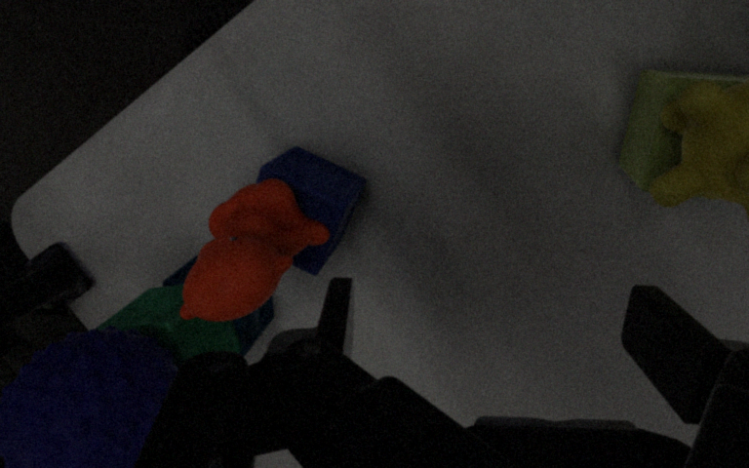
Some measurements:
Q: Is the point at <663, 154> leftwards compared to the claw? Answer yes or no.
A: no
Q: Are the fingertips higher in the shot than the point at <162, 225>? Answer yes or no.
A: no
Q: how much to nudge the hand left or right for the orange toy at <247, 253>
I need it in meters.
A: left: 0.097 m
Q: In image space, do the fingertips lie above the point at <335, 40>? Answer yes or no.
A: no
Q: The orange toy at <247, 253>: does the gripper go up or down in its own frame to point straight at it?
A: down
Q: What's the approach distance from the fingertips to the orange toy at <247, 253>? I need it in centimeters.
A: roughly 6.4 cm
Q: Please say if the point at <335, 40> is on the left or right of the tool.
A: left
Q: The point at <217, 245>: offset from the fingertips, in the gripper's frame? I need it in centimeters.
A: left: 11.4 cm, down: 1.5 cm and forward: 7.4 cm
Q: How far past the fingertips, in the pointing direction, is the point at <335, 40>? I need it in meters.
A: roughly 0.175 m
